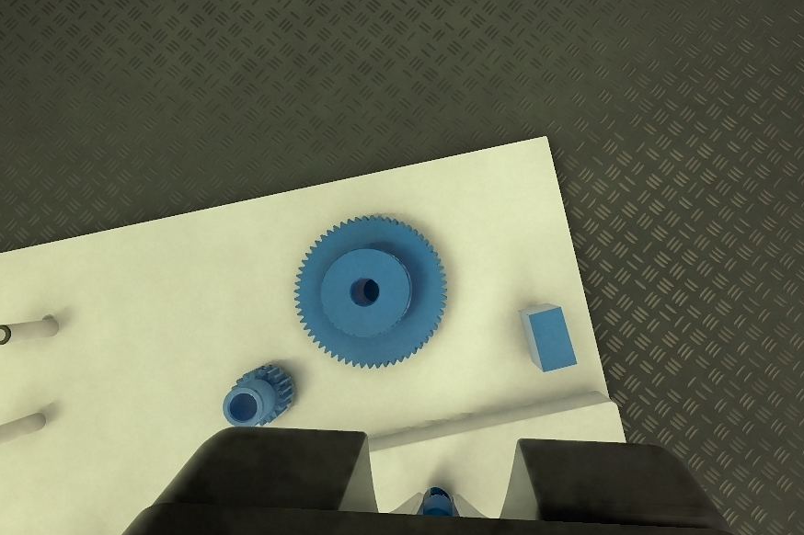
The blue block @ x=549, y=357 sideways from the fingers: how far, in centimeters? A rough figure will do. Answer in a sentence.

Laterally, the blue block @ x=549, y=357 lies away from the gripper tips by 4 cm right.

